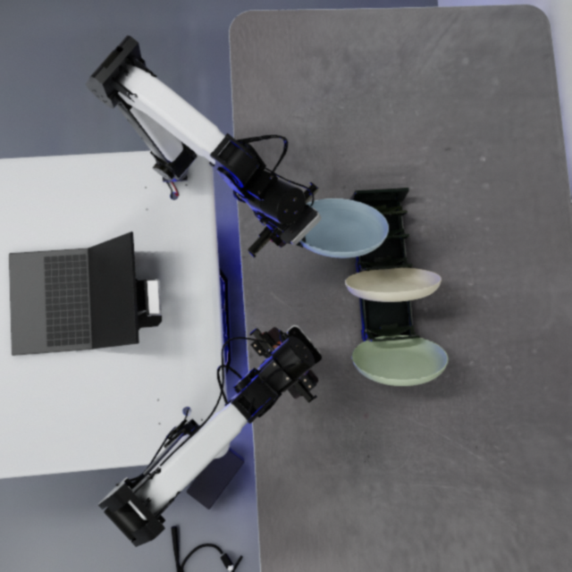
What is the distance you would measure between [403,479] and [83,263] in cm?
83.2

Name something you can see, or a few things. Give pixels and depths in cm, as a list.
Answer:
- green plate [369, 359]: 123.8 cm
- laptop [96, 298]: 123.5 cm
- cream plate [400, 280]: 128.4 cm

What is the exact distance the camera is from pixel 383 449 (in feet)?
4.154

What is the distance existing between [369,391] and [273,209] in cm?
54.5

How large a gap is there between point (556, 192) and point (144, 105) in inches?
37.79

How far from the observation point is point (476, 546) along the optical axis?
49.26 inches

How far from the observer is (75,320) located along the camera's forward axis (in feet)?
4.098

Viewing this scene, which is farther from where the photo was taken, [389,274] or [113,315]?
[389,274]

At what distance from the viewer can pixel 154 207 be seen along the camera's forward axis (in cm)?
130.4

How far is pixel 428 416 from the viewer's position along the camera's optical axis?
50.37 inches

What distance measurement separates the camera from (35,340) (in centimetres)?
124.0

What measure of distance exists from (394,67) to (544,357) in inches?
29.49

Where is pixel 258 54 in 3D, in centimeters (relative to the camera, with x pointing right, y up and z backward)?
(-6.3, 53.6, -136.0)

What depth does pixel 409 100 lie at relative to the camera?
1.365 metres

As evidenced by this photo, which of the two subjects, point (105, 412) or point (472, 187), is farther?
point (472, 187)

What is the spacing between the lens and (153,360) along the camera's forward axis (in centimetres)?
126.5

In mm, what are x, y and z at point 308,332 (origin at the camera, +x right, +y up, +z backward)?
(50, -101, -1288)
